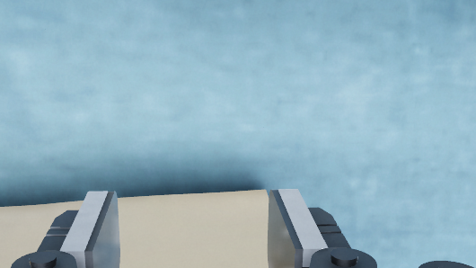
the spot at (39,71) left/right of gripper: left
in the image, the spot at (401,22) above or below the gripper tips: above
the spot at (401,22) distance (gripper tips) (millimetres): 235
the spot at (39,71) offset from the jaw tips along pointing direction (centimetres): 20
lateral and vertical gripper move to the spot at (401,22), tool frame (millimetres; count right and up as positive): (113, 31)
